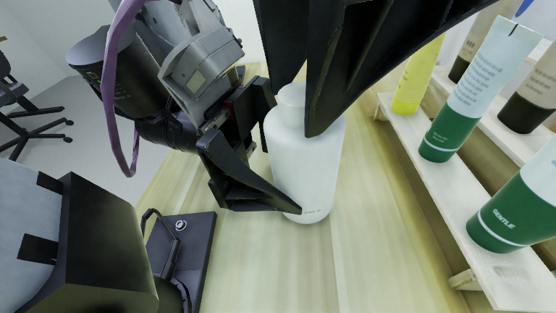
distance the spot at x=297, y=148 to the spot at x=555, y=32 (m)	0.386
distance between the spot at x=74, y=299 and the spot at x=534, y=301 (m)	0.261
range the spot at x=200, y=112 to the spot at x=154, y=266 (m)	0.168
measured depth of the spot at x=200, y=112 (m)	0.165
